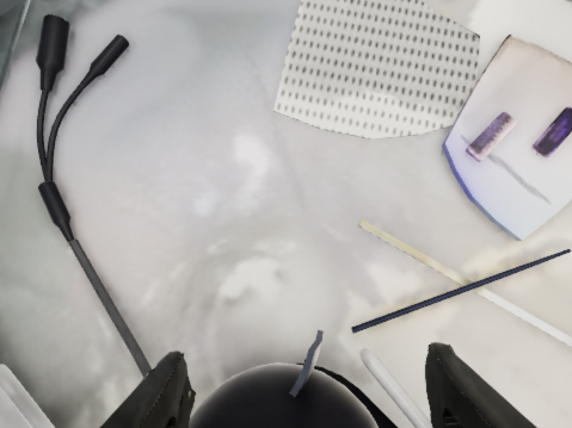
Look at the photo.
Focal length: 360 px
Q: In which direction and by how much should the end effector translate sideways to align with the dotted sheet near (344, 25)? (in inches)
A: Maybe 1.5 inches to the right.
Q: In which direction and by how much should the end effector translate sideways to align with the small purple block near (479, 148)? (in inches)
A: Maybe 4.8 inches to the right.
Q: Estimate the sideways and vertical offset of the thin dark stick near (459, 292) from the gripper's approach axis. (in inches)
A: Move the gripper 4.0 inches to the right and 2.9 inches down.
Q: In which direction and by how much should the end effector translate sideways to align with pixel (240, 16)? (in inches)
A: Maybe 1.6 inches to the left.
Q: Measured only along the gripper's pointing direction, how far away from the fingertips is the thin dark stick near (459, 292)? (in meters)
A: Looks like 0.106 meters.
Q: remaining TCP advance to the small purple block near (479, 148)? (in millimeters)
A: Close to 159 millimeters.
